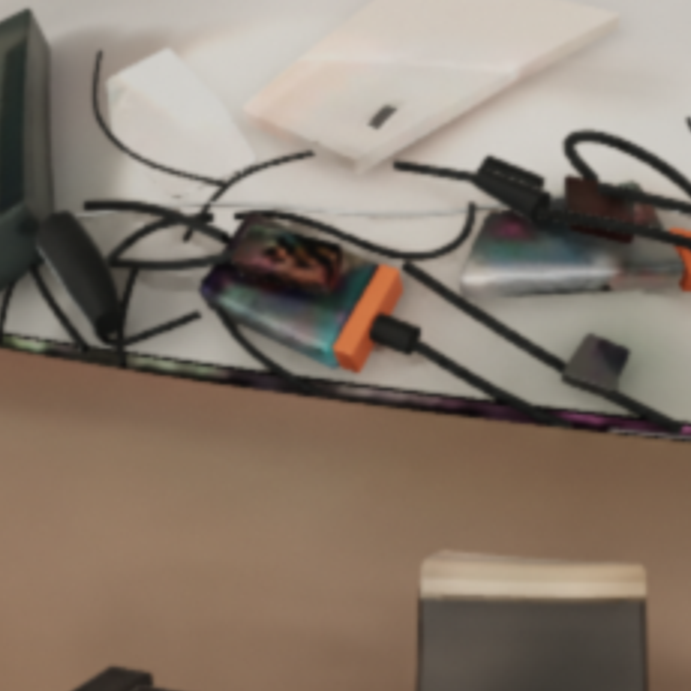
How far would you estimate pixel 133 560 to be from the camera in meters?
0.26

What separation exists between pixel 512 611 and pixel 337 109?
0.32 meters

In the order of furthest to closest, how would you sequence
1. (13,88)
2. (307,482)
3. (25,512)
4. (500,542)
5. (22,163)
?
(13,88), (22,163), (25,512), (307,482), (500,542)

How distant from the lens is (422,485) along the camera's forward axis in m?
0.24

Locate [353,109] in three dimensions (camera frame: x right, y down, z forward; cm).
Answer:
(0.1, -13.0, 35.6)

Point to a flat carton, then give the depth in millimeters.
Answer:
(398, 76), 364 millimeters

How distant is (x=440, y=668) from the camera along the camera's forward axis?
0.298 ft

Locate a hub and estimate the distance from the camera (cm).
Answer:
[313, 280], 28.2 cm

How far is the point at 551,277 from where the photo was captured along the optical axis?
277 millimetres

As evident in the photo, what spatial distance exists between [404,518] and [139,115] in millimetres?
315

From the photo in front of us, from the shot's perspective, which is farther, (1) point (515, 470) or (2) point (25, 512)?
(2) point (25, 512)

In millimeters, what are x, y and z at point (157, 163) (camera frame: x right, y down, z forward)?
(-116, -106, 382)

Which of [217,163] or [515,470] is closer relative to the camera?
[515,470]

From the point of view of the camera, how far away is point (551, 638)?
8.9 cm

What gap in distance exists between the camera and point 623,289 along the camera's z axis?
28.0 centimetres

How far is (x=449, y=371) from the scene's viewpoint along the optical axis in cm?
27.7

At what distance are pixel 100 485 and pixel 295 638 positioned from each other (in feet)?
0.35

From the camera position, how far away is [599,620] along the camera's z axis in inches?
3.50

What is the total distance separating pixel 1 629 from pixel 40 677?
0.03 m
